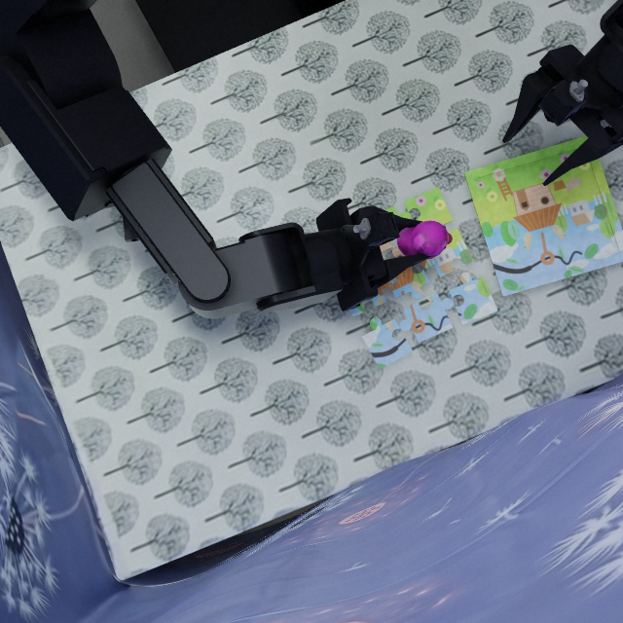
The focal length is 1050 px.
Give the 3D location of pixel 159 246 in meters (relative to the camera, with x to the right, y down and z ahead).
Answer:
(-0.143, -0.061, 0.984)

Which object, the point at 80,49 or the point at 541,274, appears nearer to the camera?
the point at 80,49

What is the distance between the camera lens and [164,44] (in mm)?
1764

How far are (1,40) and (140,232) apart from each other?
0.228 metres

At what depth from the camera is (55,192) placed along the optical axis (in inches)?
40.22

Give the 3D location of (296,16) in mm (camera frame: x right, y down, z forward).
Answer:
(-25, -492, 1749)

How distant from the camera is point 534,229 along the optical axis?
1.174 meters

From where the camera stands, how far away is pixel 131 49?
2.019 meters

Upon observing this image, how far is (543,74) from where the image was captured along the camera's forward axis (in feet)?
3.183

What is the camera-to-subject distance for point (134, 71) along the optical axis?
201.4cm

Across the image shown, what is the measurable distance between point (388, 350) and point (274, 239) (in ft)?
0.788

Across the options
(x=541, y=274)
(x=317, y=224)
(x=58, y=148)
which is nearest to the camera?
(x=58, y=148)

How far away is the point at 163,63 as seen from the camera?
79.14 inches

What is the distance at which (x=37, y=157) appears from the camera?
1016 mm

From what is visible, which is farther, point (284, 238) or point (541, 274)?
point (541, 274)

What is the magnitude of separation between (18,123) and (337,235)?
32.6 centimetres

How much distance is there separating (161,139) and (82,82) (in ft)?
0.307
